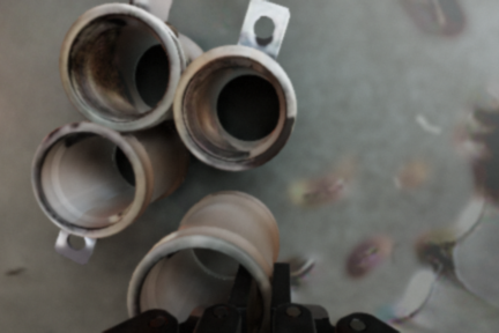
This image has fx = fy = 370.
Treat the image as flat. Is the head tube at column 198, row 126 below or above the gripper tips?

Above

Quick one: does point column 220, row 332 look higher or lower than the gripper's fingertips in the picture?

Lower

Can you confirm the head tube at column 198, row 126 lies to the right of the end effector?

No

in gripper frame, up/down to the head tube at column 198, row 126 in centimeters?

6.6 cm up

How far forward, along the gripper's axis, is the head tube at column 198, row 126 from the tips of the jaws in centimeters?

About 3.0 cm

